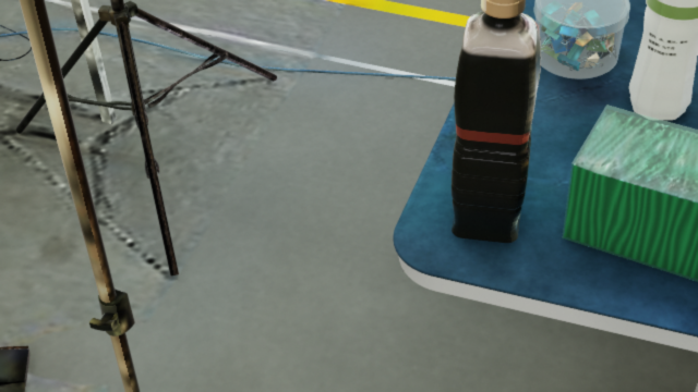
closest between the dark bottle @ 483,133 and the clear plastic tub @ 603,53: dark bottle
the surface at 640,359 distance from viewpoint (centimeters): 181
camera-to-surface at 309,34 distance (centimeters): 252
which nearer the surface at 15,25 vs the surface at 137,278: surface at 137,278
the surface at 145,245 z distance from camera (centimeters): 204
the surface at 81,382 or the surface at 606,297 farther away: surface at 81,382
